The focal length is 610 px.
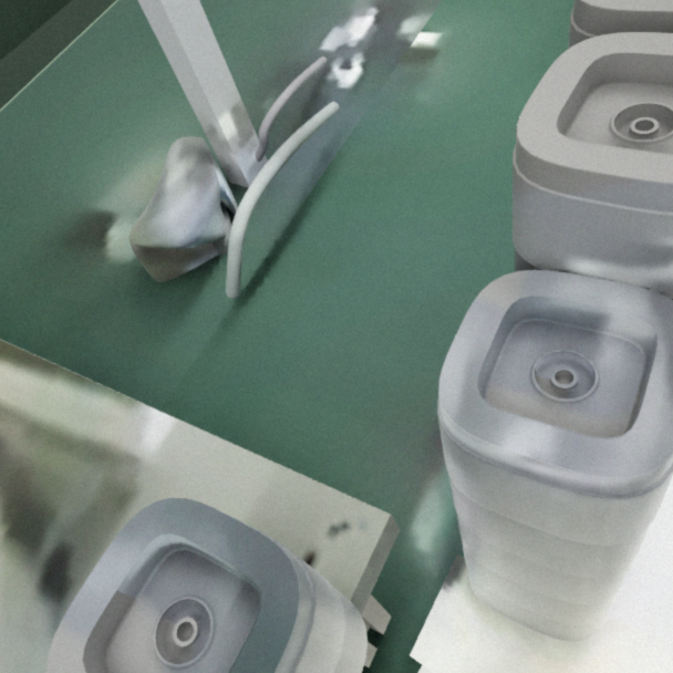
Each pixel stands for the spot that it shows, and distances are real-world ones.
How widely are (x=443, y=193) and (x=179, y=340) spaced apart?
276 mm

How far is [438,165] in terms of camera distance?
1.921 ft

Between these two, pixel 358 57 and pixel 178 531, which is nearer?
pixel 178 531

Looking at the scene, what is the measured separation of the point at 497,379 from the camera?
0.713 feet

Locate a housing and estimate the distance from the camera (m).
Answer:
(604, 385), 0.206 m

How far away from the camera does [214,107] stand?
55.5 centimetres

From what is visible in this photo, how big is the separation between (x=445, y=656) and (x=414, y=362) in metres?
0.20

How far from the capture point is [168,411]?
0.50m

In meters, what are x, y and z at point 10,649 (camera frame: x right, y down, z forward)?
(-0.162, 0.156, 0.300)

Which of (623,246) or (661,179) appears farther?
(623,246)

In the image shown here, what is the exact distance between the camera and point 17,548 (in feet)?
1.09

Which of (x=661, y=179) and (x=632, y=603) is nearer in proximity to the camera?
(x=661, y=179)

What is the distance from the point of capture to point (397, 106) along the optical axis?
652mm

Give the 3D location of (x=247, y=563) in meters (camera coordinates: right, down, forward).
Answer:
(-0.029, 0.074, 0.198)

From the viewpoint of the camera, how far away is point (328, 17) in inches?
31.24

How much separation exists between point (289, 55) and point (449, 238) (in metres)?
0.39

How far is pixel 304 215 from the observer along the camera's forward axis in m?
0.59

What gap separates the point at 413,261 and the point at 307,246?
0.344 ft
